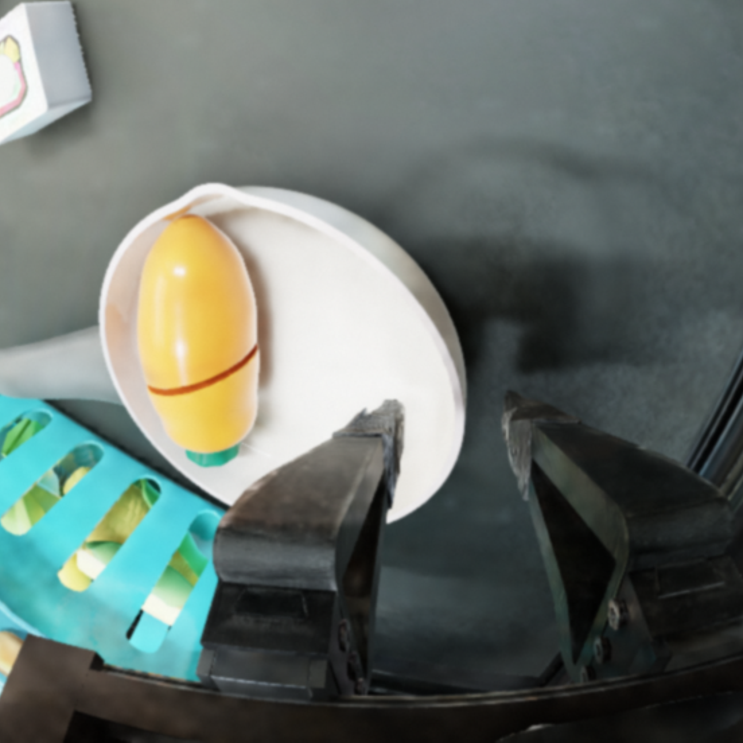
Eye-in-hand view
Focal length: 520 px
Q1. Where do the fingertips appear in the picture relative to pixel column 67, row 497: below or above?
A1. Above

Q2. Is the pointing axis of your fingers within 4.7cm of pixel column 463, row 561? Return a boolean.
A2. False

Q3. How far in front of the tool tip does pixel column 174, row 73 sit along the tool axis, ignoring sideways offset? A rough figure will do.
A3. 3cm

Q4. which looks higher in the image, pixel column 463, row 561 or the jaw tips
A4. The jaw tips

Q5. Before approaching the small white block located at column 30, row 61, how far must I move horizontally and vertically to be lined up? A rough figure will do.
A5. 12cm left / 11cm up

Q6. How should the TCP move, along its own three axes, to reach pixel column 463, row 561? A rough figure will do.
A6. 1cm right / 10cm down / 2cm forward

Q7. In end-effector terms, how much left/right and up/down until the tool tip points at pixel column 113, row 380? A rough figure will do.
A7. 11cm left / 0cm up

